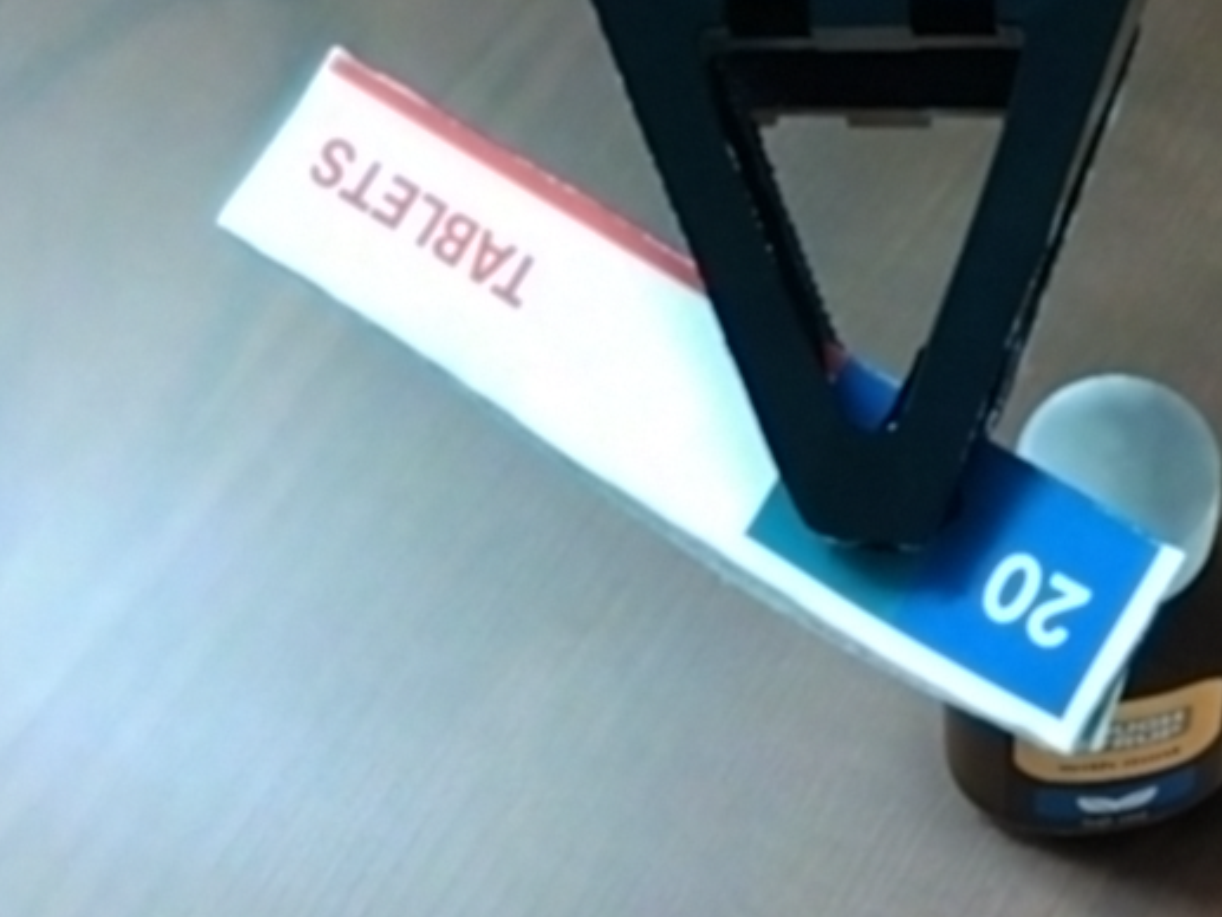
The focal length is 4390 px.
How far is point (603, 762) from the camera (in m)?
0.741
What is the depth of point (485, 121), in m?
0.802
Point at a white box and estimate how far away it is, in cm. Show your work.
Pixel: (530, 322)
Edges: (265, 153), (1127, 668)
Size in pixels = sqrt((1127 - 265)**2 + (668 - 153)**2) = 1004 px
True size ~ 11.7 cm
Depth = focal length * true size / size in pixels = 4390 * 11.7 / 1004 = 51.2 cm
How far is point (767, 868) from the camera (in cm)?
73.1
